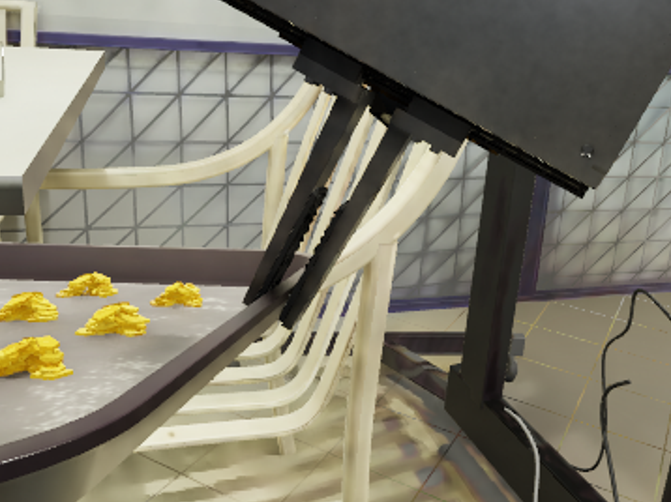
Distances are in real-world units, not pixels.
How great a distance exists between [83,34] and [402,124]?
1.477 m

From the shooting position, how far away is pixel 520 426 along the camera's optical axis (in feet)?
4.119

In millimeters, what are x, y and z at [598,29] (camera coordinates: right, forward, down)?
(89, 219, -75)

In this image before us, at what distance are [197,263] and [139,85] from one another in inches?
52.54

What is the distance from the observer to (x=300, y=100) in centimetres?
113.7

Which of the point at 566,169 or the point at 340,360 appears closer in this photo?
the point at 566,169

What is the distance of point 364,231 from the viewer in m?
0.730

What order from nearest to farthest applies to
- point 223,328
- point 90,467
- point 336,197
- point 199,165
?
point 90,467 < point 223,328 < point 336,197 < point 199,165

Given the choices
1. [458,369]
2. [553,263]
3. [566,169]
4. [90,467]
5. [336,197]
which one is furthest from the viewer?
[553,263]

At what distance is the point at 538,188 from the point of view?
6.430 feet

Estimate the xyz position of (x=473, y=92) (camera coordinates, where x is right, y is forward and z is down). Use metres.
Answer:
(0.048, 0.231, -0.055)

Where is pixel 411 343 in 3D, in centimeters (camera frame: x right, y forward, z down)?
(18.1, 162.3, 21.6)

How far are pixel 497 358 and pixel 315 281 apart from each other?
1095 millimetres

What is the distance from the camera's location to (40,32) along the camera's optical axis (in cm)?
150.8

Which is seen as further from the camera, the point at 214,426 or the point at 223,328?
the point at 214,426

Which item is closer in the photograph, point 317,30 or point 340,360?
point 317,30

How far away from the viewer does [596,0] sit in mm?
218

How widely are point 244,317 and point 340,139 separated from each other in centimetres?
7.6

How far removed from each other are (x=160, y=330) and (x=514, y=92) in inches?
6.71

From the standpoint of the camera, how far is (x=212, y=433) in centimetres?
83.3

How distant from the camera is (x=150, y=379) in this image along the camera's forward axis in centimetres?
16.1

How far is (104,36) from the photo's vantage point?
5.049 ft

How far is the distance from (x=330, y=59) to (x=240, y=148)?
0.918 meters
